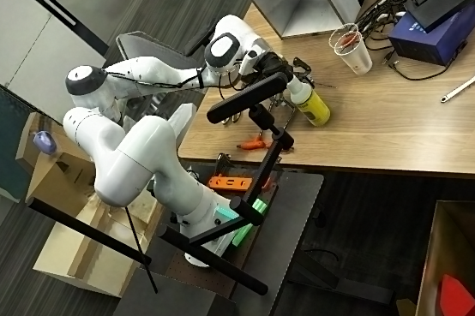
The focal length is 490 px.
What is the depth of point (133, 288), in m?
1.48
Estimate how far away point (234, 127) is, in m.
1.76
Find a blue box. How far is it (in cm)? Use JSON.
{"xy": [446, 50], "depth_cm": 130.4}
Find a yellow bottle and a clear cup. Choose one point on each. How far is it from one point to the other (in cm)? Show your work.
Yellow bottle: pixel (300, 91), depth ≈ 140.1 cm
Clear cup: pixel (345, 28), depth ≈ 144.5 cm
Gap across the image ≈ 24.1 cm
Depth gap = 144.5 − 140.1 = 4.4 cm
Distance = √(gap across the image² + depth gap²) = √(24.1² + 4.4²) = 24.5 cm
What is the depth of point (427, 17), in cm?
130.4
